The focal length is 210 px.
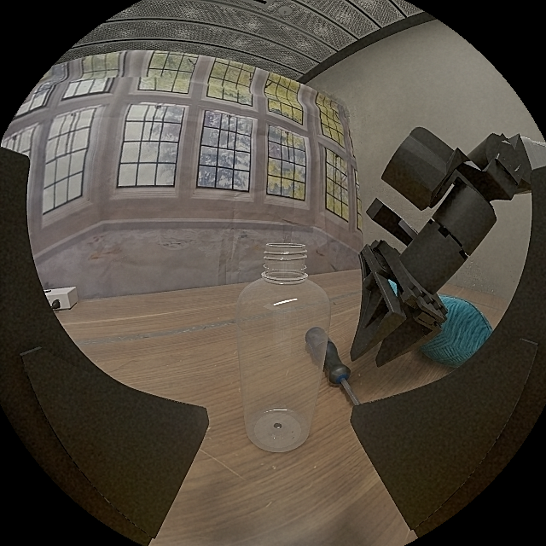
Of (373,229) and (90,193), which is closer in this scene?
(90,193)

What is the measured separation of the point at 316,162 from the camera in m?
0.747

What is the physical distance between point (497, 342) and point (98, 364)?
375 millimetres

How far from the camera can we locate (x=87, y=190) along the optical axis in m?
0.378

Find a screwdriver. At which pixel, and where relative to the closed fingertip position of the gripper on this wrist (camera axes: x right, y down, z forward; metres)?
(340, 375), offset (0.075, 0.047, 0.127)

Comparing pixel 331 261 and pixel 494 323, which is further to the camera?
pixel 331 261

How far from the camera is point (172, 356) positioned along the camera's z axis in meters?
0.270

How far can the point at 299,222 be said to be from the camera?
0.752m

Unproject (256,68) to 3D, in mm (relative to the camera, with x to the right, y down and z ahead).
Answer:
(-66, -814, 544)

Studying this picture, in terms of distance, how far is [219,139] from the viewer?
0.540m

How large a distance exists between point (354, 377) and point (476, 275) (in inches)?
32.82

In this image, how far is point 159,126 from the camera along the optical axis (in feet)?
1.429

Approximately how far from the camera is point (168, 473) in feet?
0.131

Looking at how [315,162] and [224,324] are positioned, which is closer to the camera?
[224,324]

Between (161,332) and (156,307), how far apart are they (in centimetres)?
13.8

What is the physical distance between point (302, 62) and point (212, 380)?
1933 millimetres

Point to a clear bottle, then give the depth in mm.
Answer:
[283, 327], 104 mm

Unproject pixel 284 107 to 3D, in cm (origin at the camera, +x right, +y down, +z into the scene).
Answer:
(4.5, -65.5, 64.1)

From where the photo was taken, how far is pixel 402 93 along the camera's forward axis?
676mm
